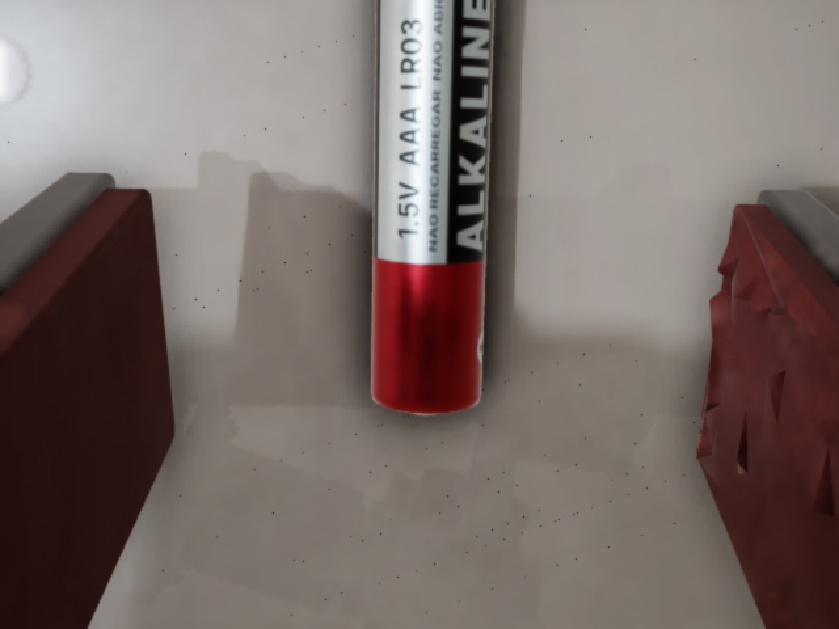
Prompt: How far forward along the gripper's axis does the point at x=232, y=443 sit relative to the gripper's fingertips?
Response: 0.6 in.

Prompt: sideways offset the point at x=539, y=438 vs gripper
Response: Right 0.4 in.

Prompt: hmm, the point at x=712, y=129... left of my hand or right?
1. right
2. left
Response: 1

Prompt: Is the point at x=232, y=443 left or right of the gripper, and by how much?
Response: Left 0.8 in.

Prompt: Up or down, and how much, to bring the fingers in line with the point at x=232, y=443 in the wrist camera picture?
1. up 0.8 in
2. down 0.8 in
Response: 2

